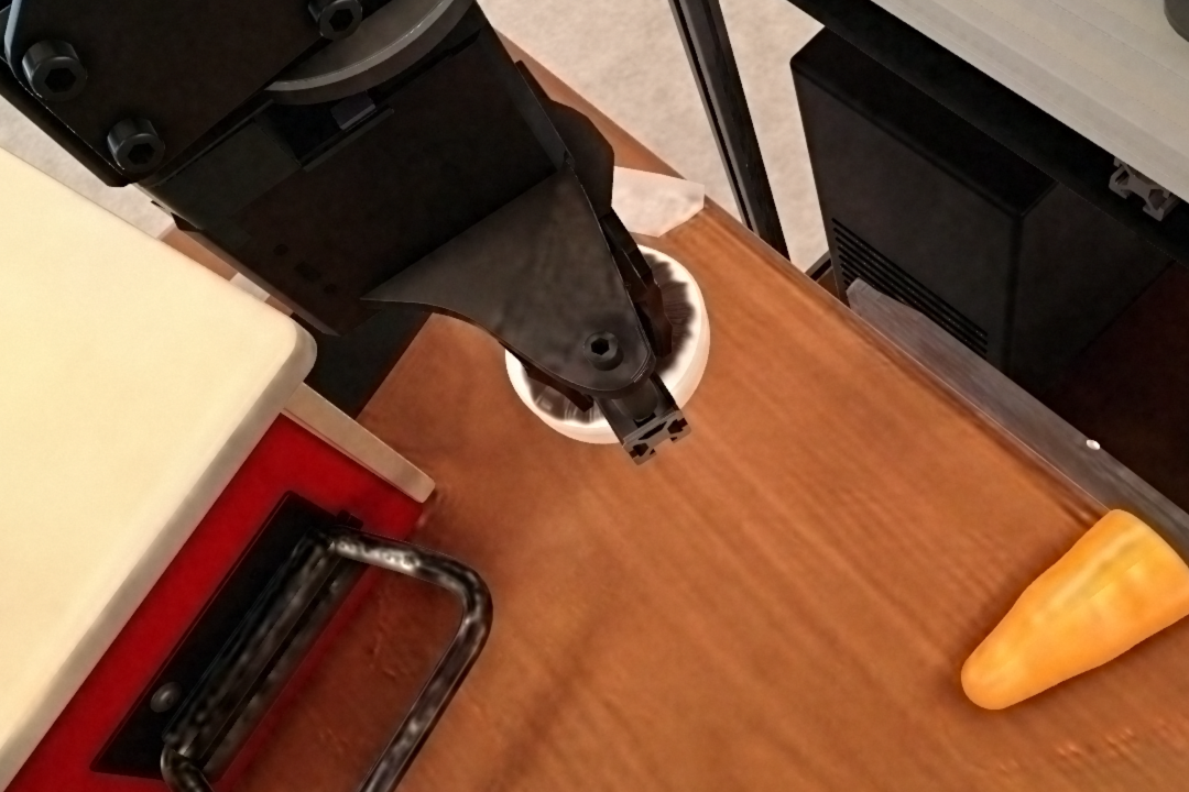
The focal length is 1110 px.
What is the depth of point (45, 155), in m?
1.44
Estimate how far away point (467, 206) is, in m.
0.16
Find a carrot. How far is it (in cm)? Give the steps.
Location: (1140, 571)
Opposite edges: (961, 674), (1173, 548)
Span in pixels = √((1173 − 961)² + (674 − 548)²) = 247 px
True span ≈ 5.9 cm
Depth = focal length × true span / span in pixels = 1110 × 5.9 / 247 = 26.5 cm
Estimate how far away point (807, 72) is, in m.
0.60
